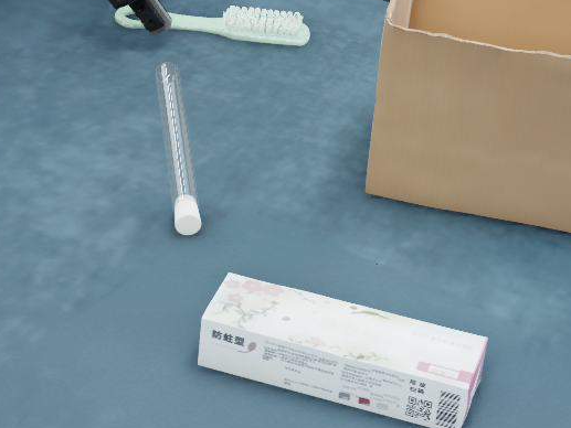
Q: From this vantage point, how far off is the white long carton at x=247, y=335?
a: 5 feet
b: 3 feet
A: a
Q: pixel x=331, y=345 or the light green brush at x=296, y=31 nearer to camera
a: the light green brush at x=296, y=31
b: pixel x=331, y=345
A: b
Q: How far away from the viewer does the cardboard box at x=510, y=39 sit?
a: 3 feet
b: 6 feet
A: b
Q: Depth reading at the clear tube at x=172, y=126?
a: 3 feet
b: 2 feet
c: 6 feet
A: c
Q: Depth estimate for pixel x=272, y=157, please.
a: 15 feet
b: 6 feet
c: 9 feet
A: b
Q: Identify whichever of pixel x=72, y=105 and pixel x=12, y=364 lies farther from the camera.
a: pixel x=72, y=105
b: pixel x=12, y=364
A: a
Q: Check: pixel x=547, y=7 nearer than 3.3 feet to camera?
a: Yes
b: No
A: b
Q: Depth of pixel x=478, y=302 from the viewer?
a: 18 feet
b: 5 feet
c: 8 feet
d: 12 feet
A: b
